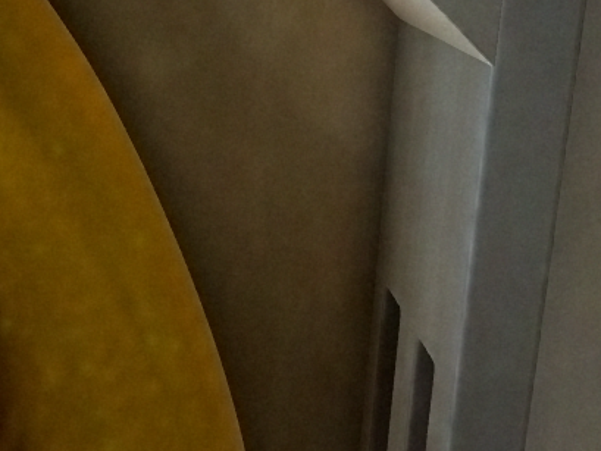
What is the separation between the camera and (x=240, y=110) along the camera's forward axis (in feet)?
0.583

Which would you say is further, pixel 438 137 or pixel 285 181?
pixel 285 181

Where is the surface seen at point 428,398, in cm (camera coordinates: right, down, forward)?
(1.7, 2.3, 16.2)

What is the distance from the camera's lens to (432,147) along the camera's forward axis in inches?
6.11

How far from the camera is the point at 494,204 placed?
13.6 cm

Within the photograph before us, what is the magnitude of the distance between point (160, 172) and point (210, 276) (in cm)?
1.8

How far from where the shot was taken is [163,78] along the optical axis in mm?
175

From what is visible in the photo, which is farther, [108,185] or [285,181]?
[285,181]

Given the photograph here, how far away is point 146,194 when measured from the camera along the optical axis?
0.155 metres

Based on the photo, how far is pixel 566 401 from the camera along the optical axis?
0.203 metres

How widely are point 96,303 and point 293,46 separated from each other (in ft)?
0.173

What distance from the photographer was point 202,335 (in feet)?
0.526

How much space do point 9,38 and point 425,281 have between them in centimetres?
6.0

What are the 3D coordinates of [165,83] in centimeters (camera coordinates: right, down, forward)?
(-2.0, -2.1, 17.5)

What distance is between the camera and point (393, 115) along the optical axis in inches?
7.05

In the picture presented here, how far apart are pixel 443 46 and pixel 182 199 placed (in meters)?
0.048
